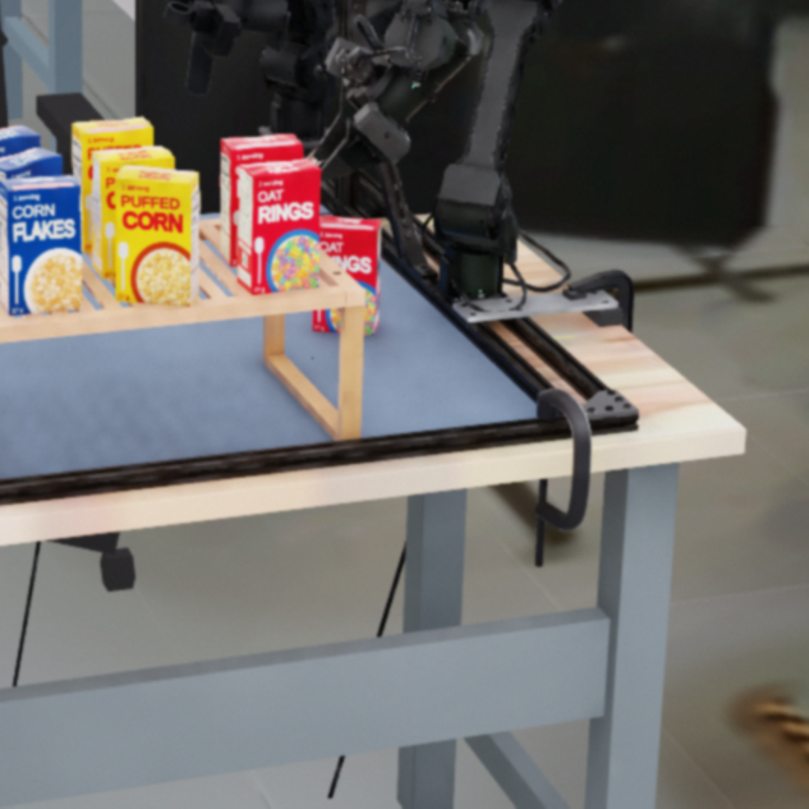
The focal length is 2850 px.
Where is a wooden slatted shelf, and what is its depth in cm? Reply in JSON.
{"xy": [332, 282], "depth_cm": 286.4}
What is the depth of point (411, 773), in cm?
377.9
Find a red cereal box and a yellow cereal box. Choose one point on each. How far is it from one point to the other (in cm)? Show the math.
Red cereal box: pixel (288, 262), depth ≈ 281.2 cm
Yellow cereal box: pixel (168, 198), depth ≈ 273.7 cm
Difference in the image plane ≈ 12.6 cm
Depth difference = 281.2 − 273.7 = 7.5 cm
Straight-line distance = √(difference in the image plane² + depth difference²) = √(12.6² + 7.5²) = 14.7 cm
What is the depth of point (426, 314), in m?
3.26
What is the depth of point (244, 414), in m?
2.96
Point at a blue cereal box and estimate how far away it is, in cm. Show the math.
Position in the image: (35, 282)
Opposite edges: (38, 176), (41, 312)
Span in pixels = √((41 − 38)² + (312 − 176)²) = 136 px
Actual span ≈ 13.2 cm
Depth = focal length × actual span / span in pixels = 2850 × 13.2 / 136 = 276.6 cm
